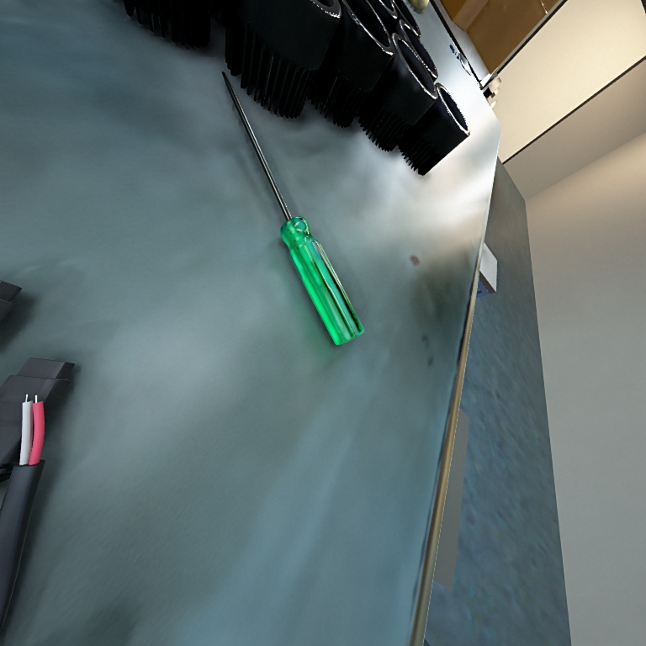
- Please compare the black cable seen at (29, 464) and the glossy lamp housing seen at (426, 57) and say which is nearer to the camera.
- the black cable
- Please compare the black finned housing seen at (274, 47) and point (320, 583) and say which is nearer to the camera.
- point (320, 583)
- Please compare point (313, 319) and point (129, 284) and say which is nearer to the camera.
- point (129, 284)
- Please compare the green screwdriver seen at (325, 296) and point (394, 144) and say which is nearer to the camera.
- the green screwdriver seen at (325, 296)
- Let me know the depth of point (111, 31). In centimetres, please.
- ~9.1 cm
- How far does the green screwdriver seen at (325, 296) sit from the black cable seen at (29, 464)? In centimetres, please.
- ~9.8 cm
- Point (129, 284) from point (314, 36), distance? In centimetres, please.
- ~15.8 cm
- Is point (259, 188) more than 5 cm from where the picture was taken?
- yes
